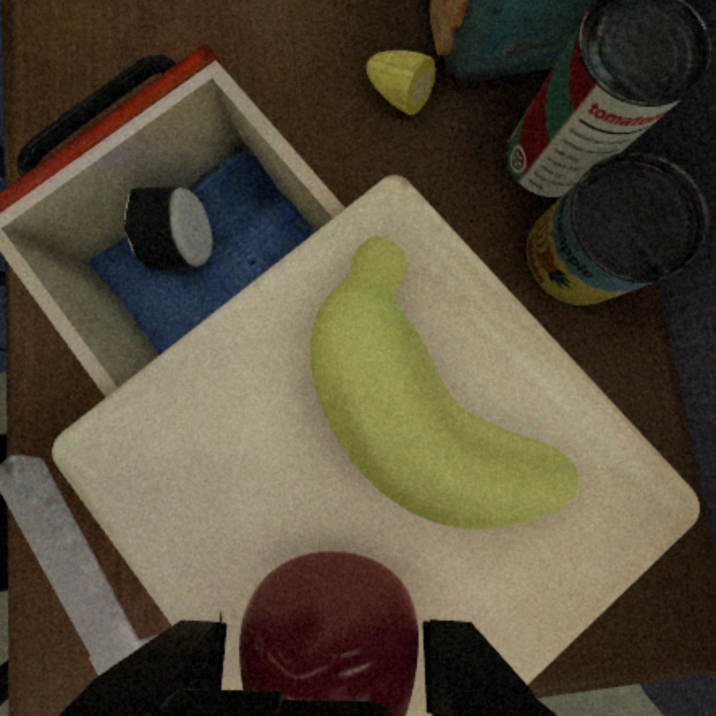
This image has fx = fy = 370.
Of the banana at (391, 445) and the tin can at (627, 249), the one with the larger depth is the tin can.
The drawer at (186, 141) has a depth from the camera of 16.3 cm.
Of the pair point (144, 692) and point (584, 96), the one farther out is point (584, 96).
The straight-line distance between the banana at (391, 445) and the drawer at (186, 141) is 16.3 cm.
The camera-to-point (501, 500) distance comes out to 9.2 cm.
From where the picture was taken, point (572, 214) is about 17.4 cm away.
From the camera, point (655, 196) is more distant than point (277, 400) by 5.8 cm.
